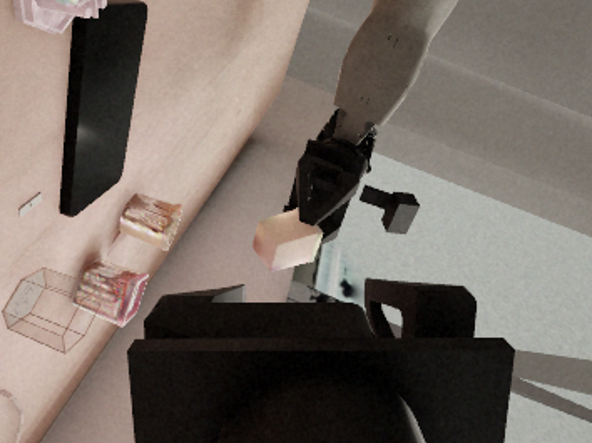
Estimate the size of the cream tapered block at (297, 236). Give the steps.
Physical span ≈ 6.6 cm
Edge pixels: (255, 251), (321, 229)
Apparent span = √((321 - 255)² + (251 - 229)²) = 70 px
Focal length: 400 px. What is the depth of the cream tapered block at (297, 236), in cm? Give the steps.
Distance = focal length × physical span / apparent span = 400 × 6.6 / 70 = 37.7 cm
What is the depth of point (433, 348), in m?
0.107
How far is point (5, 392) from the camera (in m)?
0.299
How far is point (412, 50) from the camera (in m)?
0.476
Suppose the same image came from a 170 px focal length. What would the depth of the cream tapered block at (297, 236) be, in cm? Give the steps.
Distance = focal length × physical span / apparent span = 170 × 6.6 / 70 = 16.0 cm
